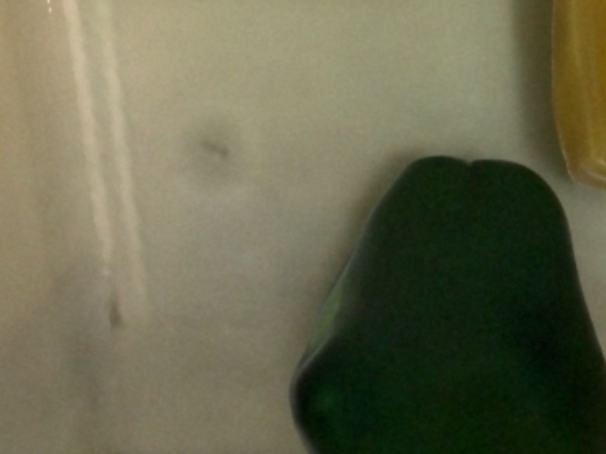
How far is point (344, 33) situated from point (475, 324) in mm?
86

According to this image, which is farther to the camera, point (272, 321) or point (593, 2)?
point (272, 321)

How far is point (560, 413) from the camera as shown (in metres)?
0.15

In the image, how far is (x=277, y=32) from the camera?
0.634 ft

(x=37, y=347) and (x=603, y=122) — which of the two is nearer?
(x=603, y=122)

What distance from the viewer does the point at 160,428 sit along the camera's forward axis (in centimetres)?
24.0

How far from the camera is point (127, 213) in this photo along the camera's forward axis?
21.6 cm

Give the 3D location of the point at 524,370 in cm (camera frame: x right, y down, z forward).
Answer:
(4.6, 3.0, 14.8)

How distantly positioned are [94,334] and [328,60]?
0.360 ft

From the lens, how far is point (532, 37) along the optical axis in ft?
0.61

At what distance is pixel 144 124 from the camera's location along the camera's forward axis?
206 millimetres

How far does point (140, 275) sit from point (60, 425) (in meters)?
0.05

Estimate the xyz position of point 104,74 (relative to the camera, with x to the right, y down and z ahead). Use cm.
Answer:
(-5.3, -4.2, 20.3)

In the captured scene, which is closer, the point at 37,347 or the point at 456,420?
the point at 456,420

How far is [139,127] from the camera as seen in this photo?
0.21 metres

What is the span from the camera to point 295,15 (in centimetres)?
19.1

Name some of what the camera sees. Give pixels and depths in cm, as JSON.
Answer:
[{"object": "green bell pepper", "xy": [417, 398], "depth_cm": 15.7}]

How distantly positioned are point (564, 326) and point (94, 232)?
0.14m
